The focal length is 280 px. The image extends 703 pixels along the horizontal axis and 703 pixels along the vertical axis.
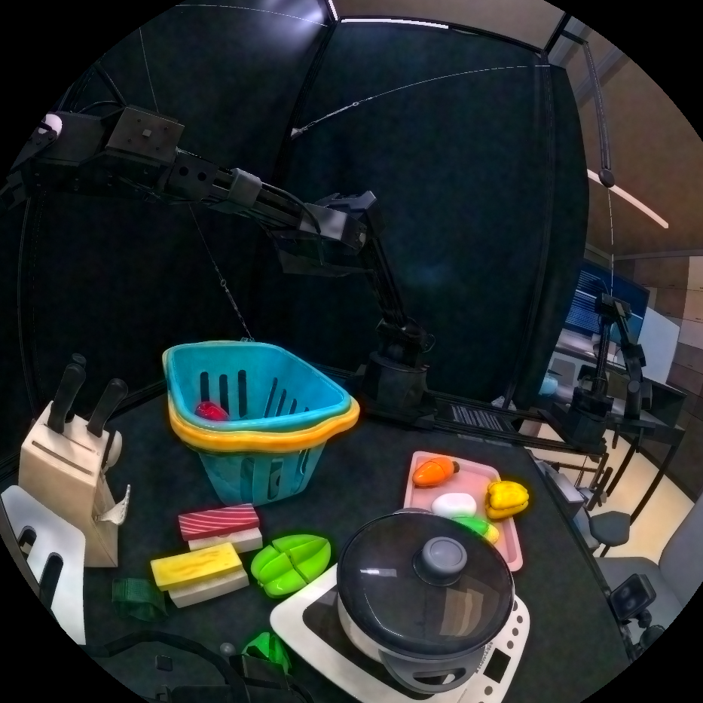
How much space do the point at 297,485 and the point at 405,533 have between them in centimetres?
19.9

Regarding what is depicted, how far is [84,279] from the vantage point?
0.838 ft

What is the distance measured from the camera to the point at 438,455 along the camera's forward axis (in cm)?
41.5

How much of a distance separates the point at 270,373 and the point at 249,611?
336mm

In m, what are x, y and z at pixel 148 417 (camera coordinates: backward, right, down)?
(-0.366, -0.337, 0.105)

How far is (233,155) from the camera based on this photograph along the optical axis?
0.48m

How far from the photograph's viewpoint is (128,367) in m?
0.38

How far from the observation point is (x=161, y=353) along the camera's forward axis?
46.0 centimetres

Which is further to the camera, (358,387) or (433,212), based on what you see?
(433,212)

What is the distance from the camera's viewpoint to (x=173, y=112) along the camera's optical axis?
280 mm

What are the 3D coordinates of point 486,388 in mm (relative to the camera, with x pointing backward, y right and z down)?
(-710, 377, 102)

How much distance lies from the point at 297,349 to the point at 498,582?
746 millimetres

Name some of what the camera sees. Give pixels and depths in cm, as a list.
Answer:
- toy kitchen knife (71, 386): 12.3 cm
- white block (205, 587): 13.9 cm
- teal basket (309, 383): 35.3 cm
- red striped block (230, 520): 20.5 cm
- dark pot lid (467, 589): 10.5 cm

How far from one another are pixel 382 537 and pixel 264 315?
2.325 ft

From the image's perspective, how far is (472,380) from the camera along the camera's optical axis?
0.72m

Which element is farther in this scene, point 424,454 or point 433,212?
point 433,212

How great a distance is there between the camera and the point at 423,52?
0.50 meters

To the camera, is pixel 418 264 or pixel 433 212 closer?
pixel 433 212
